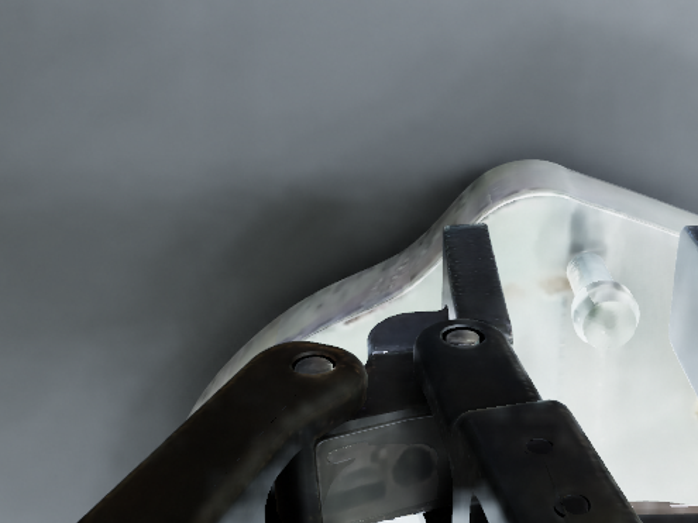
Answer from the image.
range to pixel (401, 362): 13.3cm
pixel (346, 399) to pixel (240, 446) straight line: 1.5cm
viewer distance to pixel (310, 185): 21.4cm
